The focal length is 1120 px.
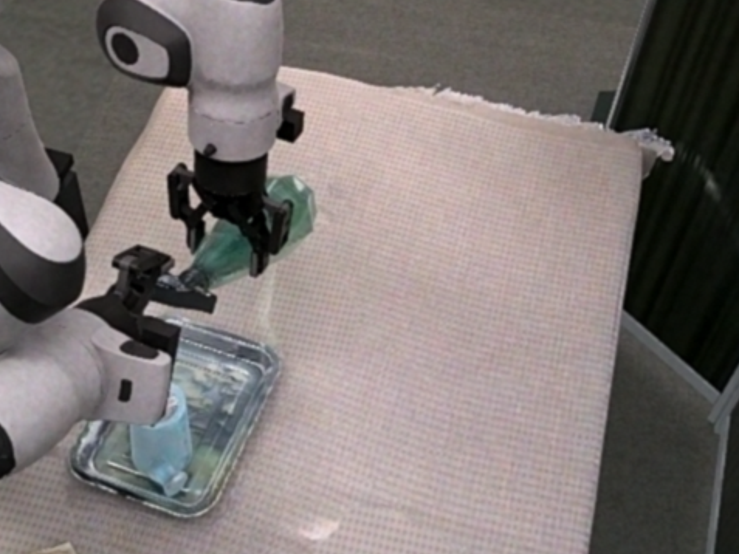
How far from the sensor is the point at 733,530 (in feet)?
6.241

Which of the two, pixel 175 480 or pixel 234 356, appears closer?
pixel 175 480

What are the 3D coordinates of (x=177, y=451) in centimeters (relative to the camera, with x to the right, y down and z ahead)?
(-22.0, 19.9, 127.2)

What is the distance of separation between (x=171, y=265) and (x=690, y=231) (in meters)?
1.234

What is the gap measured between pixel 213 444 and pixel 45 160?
48.6 cm

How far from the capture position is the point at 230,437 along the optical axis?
133.8cm

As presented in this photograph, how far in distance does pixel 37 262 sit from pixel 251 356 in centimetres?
62.9

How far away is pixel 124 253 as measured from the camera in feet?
3.343

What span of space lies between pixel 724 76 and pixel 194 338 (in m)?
0.965

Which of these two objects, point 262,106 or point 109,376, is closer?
point 109,376

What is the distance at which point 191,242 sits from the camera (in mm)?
1219

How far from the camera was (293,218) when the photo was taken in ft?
4.172

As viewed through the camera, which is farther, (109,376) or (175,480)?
(175,480)

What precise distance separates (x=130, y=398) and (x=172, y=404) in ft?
1.046

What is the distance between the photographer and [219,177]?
1.109 m

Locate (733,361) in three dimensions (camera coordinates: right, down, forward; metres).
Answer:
(0.680, 0.159, 2.135)

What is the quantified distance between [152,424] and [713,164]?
4.215 ft

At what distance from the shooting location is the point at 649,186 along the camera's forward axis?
208.2 centimetres

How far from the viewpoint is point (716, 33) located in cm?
179.0

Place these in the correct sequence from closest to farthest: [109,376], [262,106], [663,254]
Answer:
[109,376]
[262,106]
[663,254]

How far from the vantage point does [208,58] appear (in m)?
1.018

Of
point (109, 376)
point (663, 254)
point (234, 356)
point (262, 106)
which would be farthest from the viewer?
point (663, 254)

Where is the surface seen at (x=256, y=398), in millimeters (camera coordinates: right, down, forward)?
(-138, 148, 1359)
